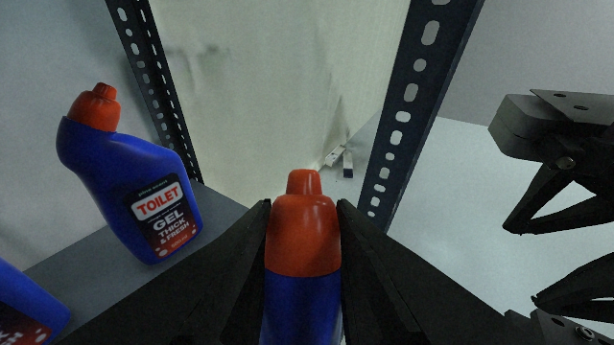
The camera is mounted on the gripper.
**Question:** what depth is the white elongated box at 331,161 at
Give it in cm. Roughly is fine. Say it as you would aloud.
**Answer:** Two hundred six centimetres

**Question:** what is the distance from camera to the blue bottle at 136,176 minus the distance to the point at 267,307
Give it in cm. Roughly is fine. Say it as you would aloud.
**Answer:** Fourteen centimetres

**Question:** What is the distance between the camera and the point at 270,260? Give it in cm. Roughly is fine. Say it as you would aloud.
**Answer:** Eight centimetres

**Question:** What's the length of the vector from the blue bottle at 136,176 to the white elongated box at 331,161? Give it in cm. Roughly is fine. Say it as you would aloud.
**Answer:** One hundred ninety centimetres

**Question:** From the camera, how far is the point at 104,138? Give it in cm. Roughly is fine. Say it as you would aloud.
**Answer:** Nineteen centimetres

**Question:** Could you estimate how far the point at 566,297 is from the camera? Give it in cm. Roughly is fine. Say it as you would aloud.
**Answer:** Twelve centimetres

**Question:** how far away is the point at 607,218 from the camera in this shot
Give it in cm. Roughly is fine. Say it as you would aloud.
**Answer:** Fifteen centimetres

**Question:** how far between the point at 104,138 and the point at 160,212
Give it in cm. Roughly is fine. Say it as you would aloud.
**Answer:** Ten centimetres

